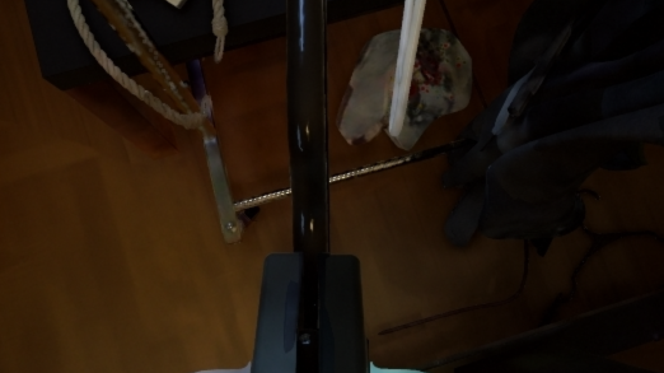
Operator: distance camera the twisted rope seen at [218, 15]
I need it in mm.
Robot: 650 mm
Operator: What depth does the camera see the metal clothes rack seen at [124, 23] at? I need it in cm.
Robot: 53.7 cm
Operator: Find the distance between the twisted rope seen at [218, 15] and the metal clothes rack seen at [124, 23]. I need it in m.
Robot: 0.134 m
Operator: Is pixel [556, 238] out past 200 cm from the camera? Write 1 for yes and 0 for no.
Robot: 0
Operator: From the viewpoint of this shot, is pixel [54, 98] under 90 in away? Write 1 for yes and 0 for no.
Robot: 1
